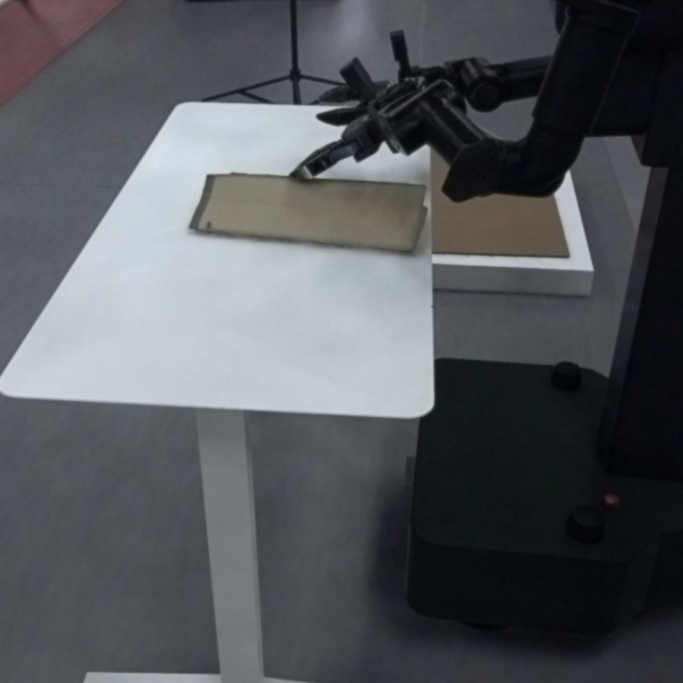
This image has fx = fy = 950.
**Question:** what depth is the white box @ 476,278 at
(Unit: meters)
**Answer:** 3.05 meters.

**Question:** Which is the closer of the two, pixel 294,130 or pixel 530,303?
**Answer:** Pixel 294,130.

**Question:** How far does pixel 161,148 lie from the point of view of this shot in meters?
**Answer:** 2.02 meters.

